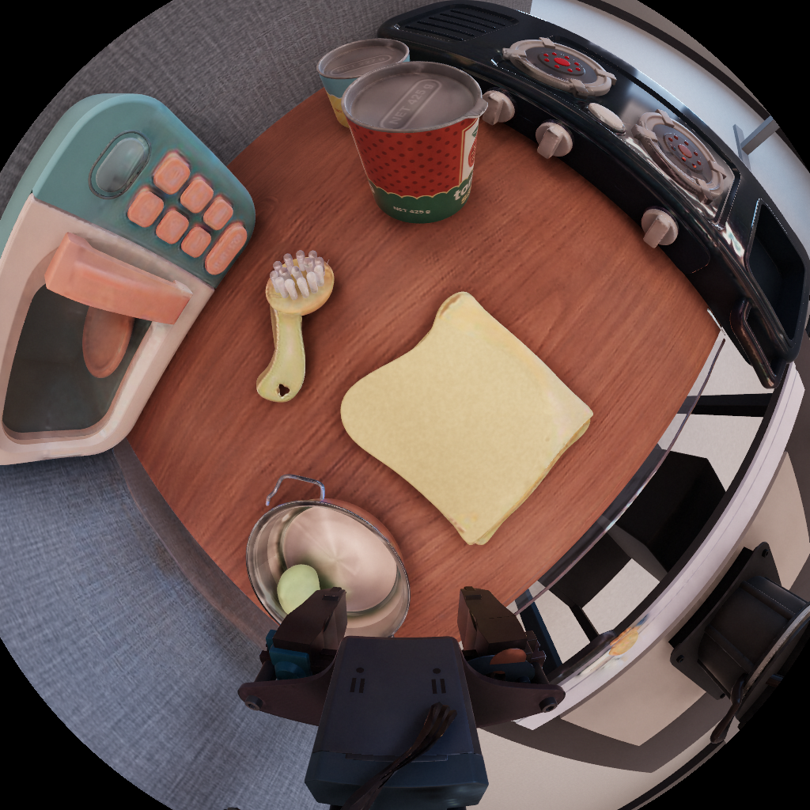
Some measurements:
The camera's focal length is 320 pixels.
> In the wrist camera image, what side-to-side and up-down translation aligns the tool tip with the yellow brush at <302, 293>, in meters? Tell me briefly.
Jog 0.054 m left and 0.150 m up.
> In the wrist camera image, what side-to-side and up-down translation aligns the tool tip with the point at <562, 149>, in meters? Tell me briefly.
Jog 0.105 m right and 0.260 m up.
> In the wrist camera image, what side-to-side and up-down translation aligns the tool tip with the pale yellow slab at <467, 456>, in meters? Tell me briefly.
Jog 0.034 m right and 0.063 m up.
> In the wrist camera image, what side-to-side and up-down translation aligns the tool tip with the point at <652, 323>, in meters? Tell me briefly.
Jog 0.163 m right and 0.144 m up.
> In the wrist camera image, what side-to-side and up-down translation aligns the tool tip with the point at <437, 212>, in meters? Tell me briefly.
Jog 0.021 m right and 0.204 m up.
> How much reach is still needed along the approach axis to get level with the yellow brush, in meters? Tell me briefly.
The yellow brush is 0.035 m ahead.
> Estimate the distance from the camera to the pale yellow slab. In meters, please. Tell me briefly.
It's about 0.167 m away.
